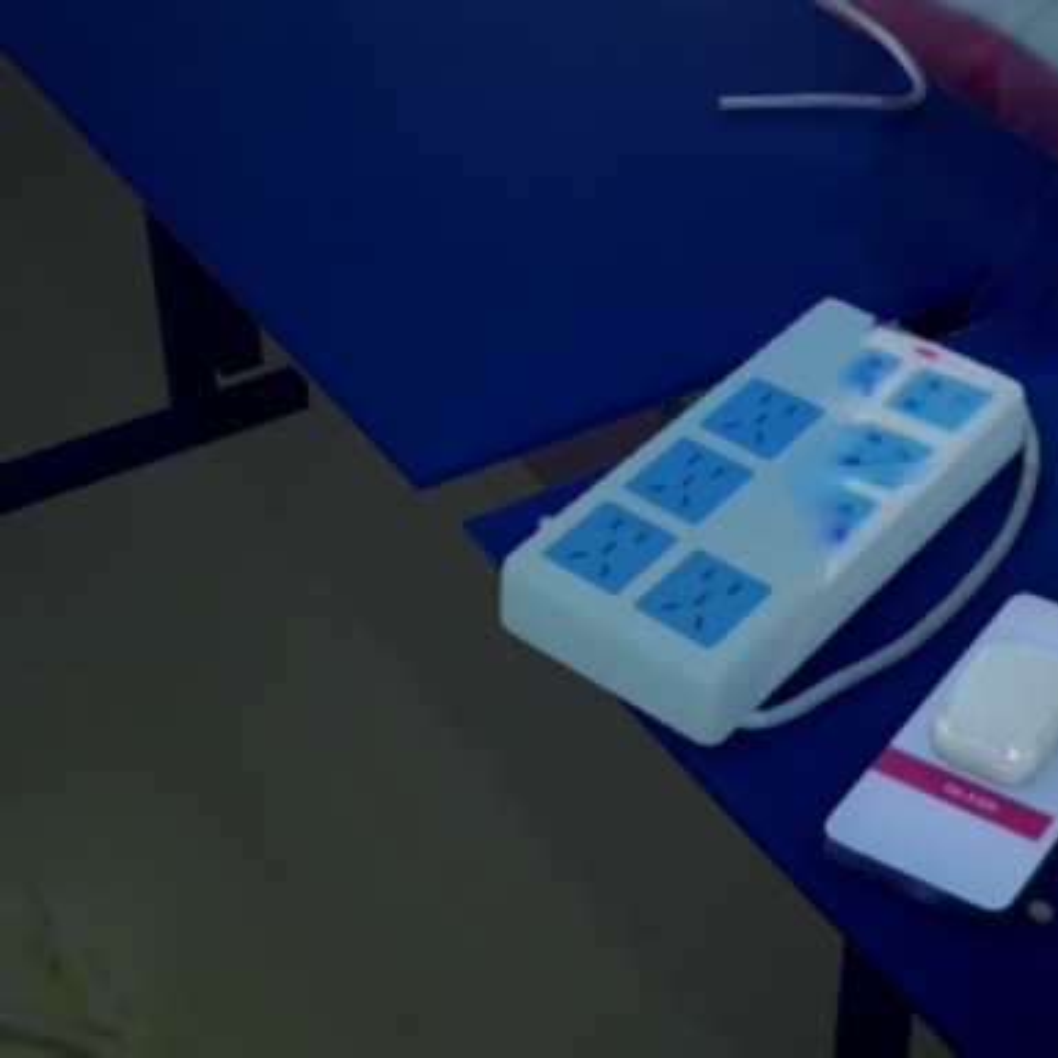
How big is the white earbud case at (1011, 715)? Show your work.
Actual size ≈ 4.1 cm
Endpoints: (959, 677), (1057, 749)
Size in pixels = √((1057 − 959)² + (749 − 677)²) = 122 px
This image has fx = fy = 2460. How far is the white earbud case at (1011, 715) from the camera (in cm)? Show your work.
Depth = focal length × actual size ÷ size in pixels = 2460 × 4.1 ÷ 122 = 82.7 cm
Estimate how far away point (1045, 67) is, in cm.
124.9
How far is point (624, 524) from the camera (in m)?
0.891
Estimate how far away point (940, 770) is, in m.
0.824
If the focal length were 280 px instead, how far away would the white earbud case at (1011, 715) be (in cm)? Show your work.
Depth = focal length × actual size ÷ size in pixels = 280 × 4.1 ÷ 122 = 9.4 cm
